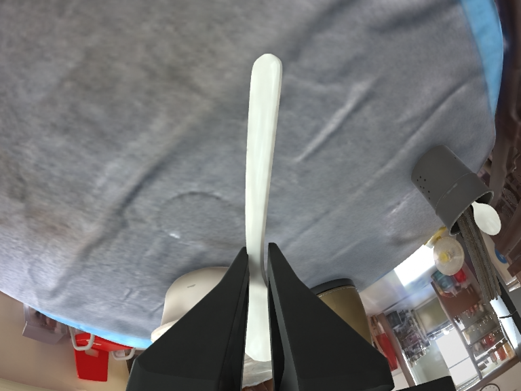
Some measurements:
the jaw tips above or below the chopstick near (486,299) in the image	above
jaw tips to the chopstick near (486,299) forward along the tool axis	7 centimeters
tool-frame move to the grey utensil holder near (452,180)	right by 24 centimeters, down by 4 centimeters, forward by 16 centimeters
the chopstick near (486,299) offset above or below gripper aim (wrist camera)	down by 19 centimeters
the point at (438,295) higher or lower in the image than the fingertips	lower
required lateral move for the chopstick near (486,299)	right
